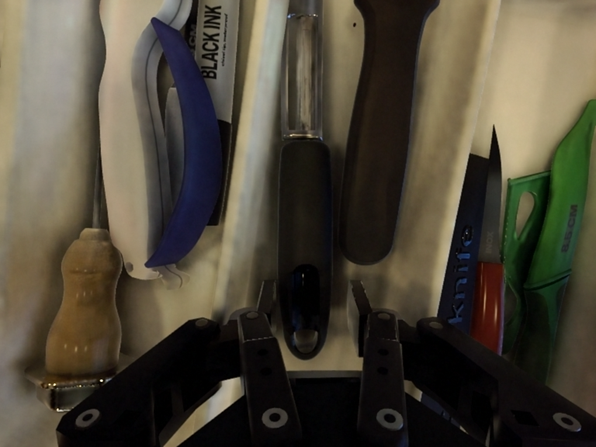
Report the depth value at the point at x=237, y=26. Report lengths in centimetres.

16.5 centimetres from the camera.

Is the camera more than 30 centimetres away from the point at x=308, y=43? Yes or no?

no

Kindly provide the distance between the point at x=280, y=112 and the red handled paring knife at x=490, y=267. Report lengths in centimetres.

Just about 14.0 centimetres.

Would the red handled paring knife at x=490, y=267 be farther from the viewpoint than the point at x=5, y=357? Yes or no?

yes

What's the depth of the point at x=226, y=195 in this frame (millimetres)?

183 millimetres.

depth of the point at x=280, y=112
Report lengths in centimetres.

It's about 17.9 centimetres away.

